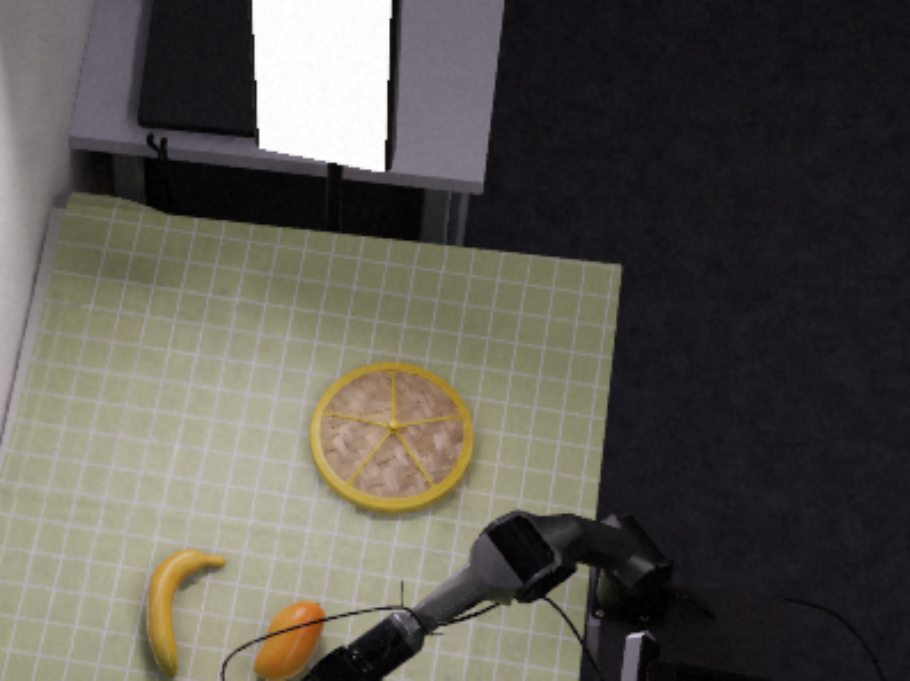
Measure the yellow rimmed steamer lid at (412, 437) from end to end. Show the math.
Physical size ≈ 22.0 cm
Endpoints: (309, 437), (473, 437)
Size in pixels = 473 - 309 = 164 px
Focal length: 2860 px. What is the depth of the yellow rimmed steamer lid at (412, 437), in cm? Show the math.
Depth = focal length · physical size / size in pixels = 2860 · 22.0 / 164 = 383.7 cm
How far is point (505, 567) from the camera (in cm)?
337.0
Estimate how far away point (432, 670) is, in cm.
369.5
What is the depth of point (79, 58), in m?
4.120
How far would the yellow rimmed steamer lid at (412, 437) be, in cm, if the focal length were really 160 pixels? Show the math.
Depth = focal length · physical size / size in pixels = 160 · 22.0 / 164 = 21.5 cm
